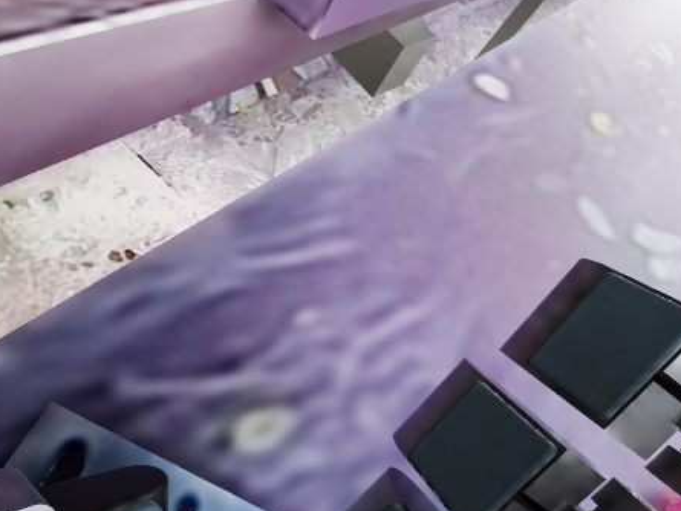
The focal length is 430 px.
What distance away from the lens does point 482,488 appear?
8.0 cm

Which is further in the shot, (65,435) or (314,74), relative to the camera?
(314,74)

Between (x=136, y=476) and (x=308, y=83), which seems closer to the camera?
(x=136, y=476)

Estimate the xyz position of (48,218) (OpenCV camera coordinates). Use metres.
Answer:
(-0.672, -0.087, 0.902)

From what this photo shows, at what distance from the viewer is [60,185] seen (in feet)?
3.13

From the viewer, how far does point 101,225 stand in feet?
3.12

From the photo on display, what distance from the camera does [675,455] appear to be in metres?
0.08

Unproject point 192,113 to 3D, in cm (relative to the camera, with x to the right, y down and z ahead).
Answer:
(-45.1, -42.0, 125.4)

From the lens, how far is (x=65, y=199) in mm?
942

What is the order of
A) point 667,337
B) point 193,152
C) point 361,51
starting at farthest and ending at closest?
point 193,152, point 361,51, point 667,337

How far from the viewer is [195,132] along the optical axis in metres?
1.22

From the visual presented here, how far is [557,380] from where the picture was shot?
81 mm

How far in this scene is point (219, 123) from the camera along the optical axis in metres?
1.28

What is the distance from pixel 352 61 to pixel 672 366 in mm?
455

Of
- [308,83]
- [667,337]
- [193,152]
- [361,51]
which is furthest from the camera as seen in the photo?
[308,83]

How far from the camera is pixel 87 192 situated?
0.98 meters

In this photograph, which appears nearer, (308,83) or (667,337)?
(667,337)

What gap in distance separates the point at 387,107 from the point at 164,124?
87.2 cm

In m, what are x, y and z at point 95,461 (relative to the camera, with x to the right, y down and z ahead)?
(-0.061, 0.051, 0.095)

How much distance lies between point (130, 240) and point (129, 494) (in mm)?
1007

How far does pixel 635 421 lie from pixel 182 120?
132.9 cm

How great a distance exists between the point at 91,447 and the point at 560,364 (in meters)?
0.11

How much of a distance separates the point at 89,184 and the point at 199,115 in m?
0.41
